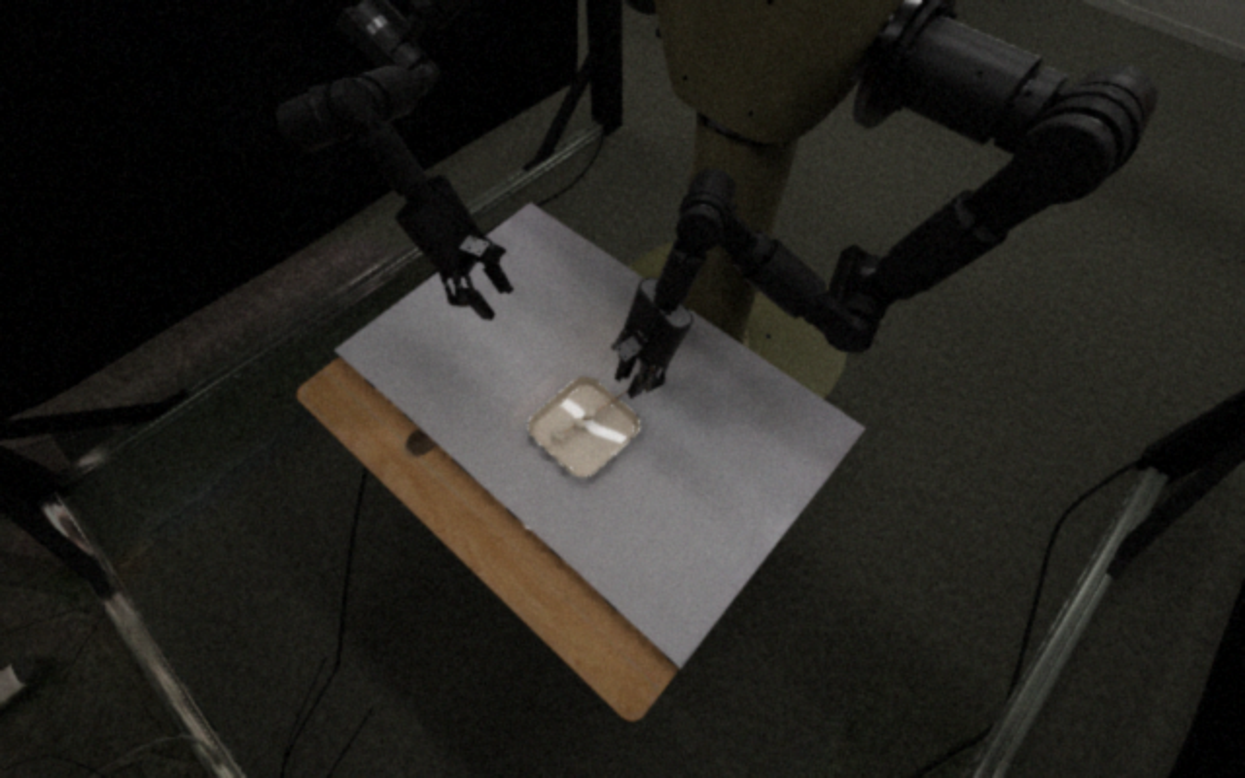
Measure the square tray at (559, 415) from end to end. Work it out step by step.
Physical span ≈ 14.8 cm
Endpoints: (552, 455), (613, 395)
Apparent span = √((613 − 552)² + (455 − 395)²) = 86 px
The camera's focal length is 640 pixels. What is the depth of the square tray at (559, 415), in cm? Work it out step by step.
Depth = focal length × physical span / apparent span = 640 × 14.8 / 86 = 110.1 cm
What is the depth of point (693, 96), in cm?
86.0
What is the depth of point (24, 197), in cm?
134.4
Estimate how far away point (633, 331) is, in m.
0.958
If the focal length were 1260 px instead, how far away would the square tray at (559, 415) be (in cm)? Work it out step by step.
Depth = focal length × physical span / apparent span = 1260 × 14.8 / 86 = 216.8 cm
